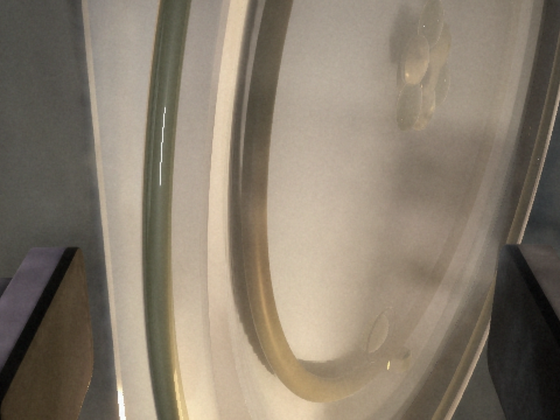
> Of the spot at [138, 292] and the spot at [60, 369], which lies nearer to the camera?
The spot at [60, 369] is closest.
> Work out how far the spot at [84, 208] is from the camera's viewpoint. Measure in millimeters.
About 125 millimetres from the camera.
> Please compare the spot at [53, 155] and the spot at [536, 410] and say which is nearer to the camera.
It looks like the spot at [536, 410] is nearer.
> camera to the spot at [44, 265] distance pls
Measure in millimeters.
Maybe 109 millimetres.
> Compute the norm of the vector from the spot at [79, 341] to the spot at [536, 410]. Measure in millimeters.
approx 60 millimetres
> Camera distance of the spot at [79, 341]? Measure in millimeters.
Approximately 115 millimetres.
